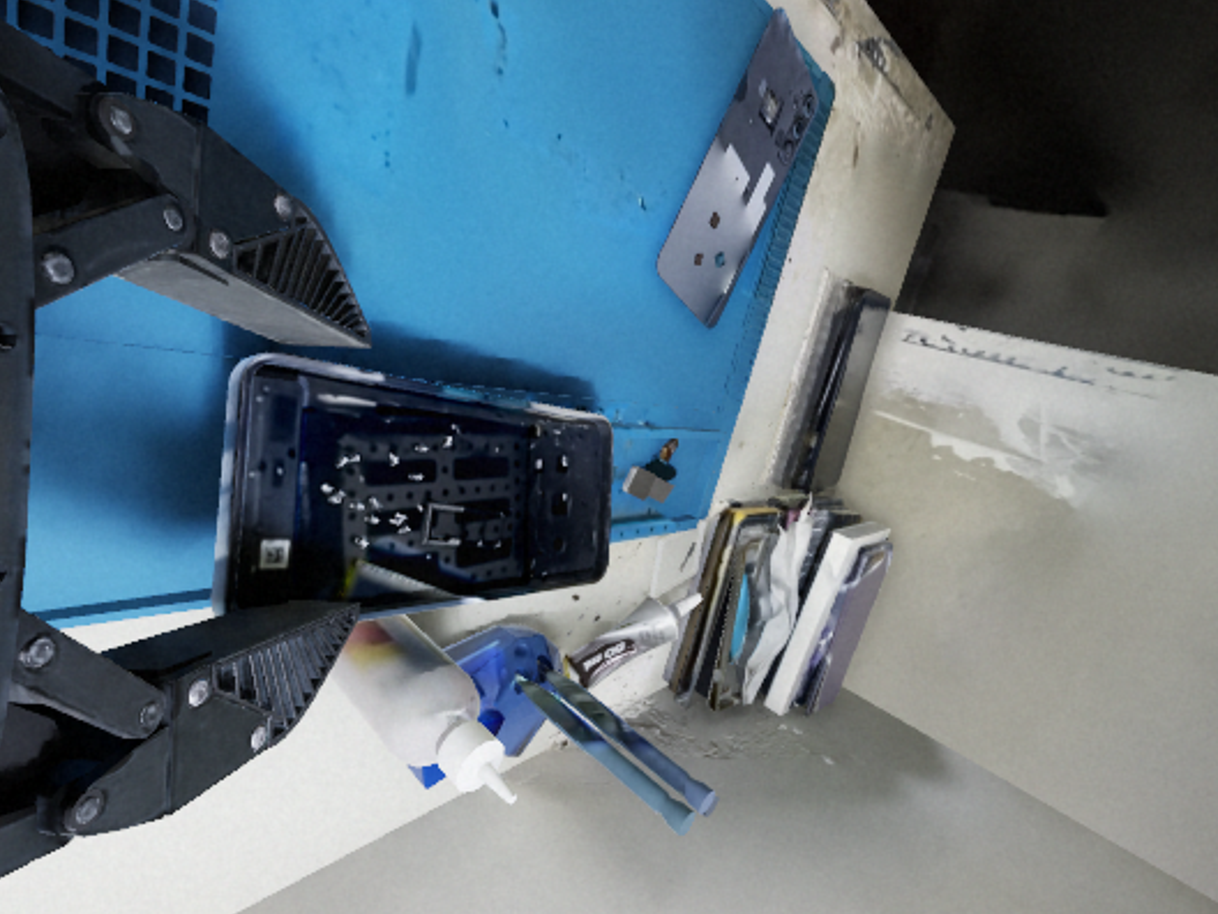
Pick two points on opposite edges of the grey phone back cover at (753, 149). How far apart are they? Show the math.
Actual size ≈ 15.1 cm
Edge pixels: (682, 300), (800, 51)
Size in pixels = √((800 - 682)² + (300 - 51)²) = 276 px
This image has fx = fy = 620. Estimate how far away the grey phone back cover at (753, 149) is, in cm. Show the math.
Distance from the camera = focal length · actual size / size in pixels = 620 · 15.1 / 276 = 33.9 cm
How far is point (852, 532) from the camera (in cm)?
47.6
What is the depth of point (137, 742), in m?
0.101
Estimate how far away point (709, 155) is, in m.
0.313
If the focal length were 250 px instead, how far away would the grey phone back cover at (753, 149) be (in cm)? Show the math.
Distance from the camera = focal length · actual size / size in pixels = 250 · 15.1 / 276 = 13.7 cm
